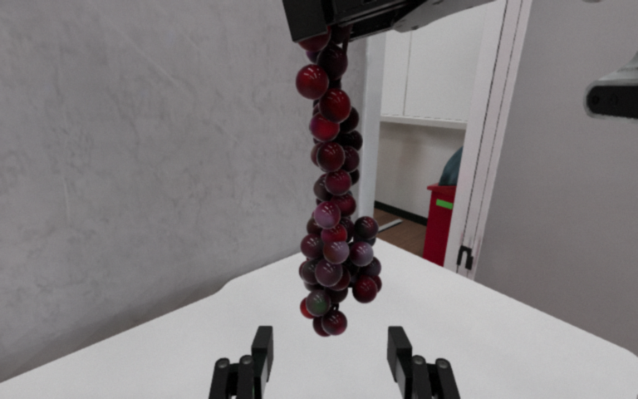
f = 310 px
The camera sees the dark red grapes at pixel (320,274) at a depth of 21 centimeters.
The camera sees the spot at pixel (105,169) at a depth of 47 centimeters.
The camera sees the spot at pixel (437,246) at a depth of 170 centimeters.
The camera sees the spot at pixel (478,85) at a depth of 127 centimeters.
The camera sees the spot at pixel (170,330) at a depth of 52 centimeters.
